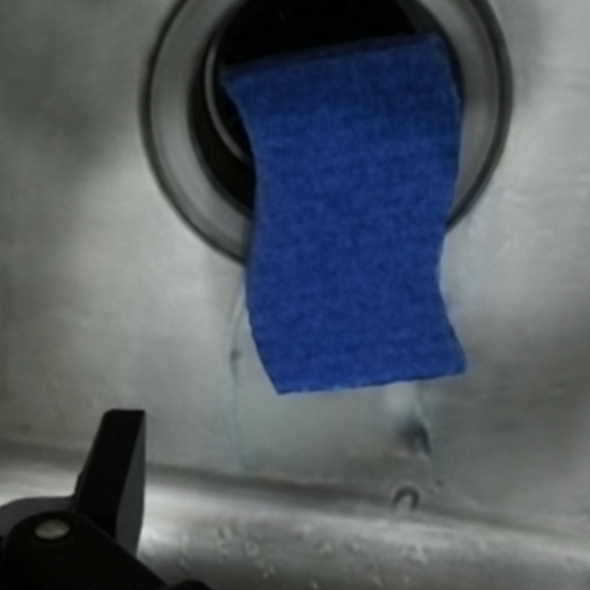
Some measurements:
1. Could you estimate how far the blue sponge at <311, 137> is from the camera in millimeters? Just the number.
277
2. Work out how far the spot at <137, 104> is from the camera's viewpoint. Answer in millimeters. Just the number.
287
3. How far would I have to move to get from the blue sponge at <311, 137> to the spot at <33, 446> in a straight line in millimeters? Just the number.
161
